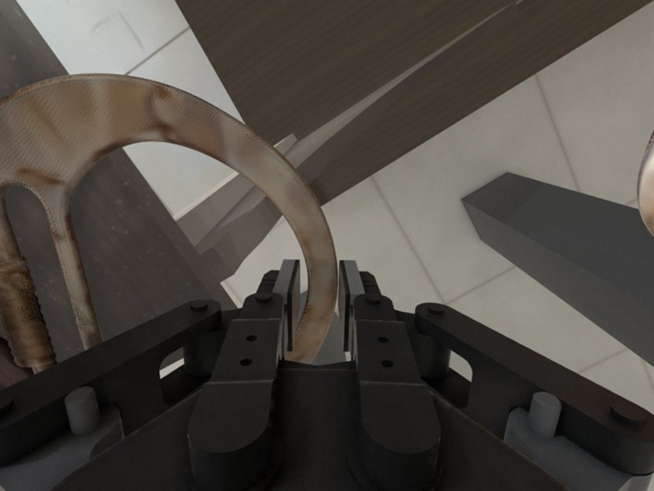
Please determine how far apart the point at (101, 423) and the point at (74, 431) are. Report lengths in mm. 5
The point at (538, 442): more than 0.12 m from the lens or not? no
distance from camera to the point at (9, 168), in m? 0.133
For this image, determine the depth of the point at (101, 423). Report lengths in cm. 7.4
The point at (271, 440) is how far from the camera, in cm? 6.1
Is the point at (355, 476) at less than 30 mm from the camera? no
